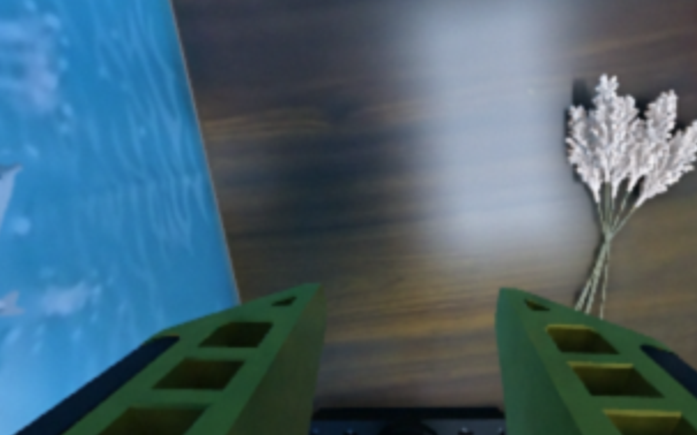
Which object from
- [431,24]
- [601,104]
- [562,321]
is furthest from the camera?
[431,24]

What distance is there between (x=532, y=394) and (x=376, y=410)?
0.35 meters

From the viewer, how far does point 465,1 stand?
0.860 ft

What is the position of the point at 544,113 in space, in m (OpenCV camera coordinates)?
(0.175, -0.092, 0.271)

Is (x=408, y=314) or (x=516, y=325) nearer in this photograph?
(x=516, y=325)

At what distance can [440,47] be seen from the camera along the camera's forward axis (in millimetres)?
276

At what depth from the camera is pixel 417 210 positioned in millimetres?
317

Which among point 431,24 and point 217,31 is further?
point 217,31

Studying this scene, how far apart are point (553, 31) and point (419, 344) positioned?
31.5cm

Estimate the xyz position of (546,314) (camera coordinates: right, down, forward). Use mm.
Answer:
(44, 21, 73)

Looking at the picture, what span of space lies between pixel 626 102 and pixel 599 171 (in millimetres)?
61

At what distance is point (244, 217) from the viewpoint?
1.162 feet

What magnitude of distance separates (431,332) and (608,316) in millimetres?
171

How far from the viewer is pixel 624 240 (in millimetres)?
282

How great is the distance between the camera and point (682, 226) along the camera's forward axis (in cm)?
26.8

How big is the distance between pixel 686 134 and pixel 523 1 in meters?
0.17

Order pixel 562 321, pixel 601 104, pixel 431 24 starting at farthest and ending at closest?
1. pixel 431 24
2. pixel 601 104
3. pixel 562 321

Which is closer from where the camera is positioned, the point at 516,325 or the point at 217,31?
the point at 516,325

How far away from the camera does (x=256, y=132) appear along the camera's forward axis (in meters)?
0.33

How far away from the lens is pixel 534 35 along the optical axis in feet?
0.84

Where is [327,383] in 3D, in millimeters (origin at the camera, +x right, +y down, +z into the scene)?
(-13, 162, 381)

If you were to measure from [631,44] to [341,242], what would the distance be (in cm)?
31.4

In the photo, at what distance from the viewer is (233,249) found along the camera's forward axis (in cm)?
36.5
